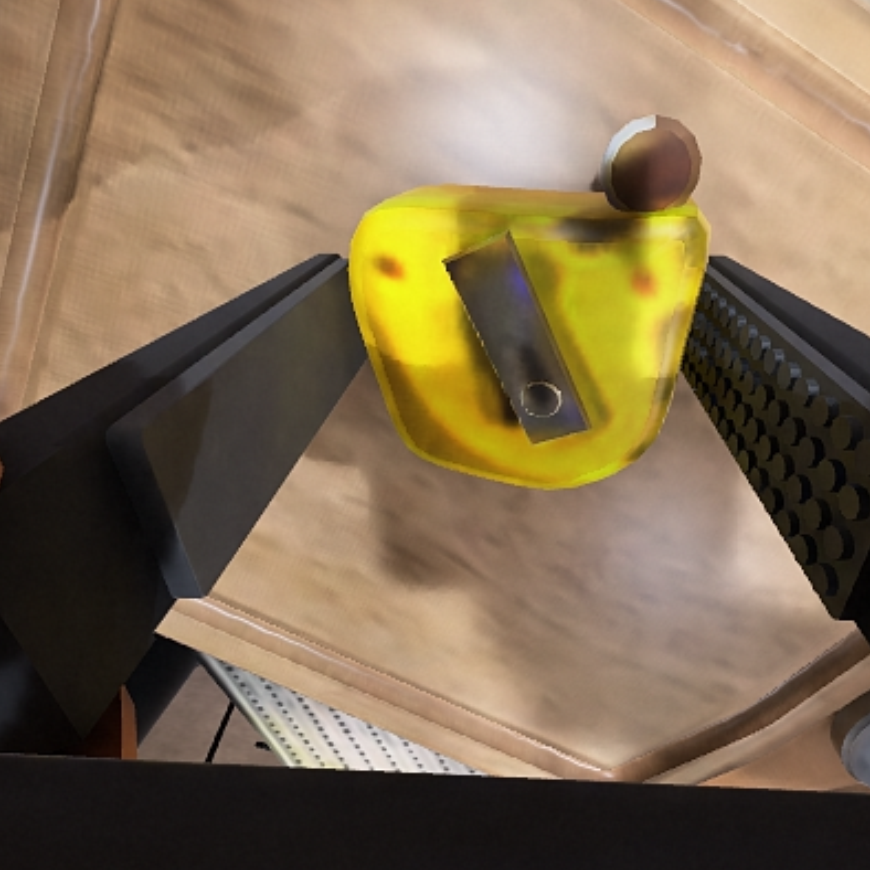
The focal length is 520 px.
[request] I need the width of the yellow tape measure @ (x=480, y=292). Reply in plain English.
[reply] Just about 5.8 cm.
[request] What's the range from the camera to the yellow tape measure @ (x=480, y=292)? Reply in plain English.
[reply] Roughly 8.1 cm.
